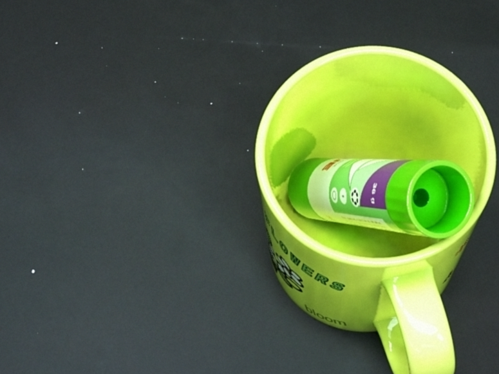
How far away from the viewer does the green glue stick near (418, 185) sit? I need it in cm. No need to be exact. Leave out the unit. 34
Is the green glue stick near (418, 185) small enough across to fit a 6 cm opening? yes
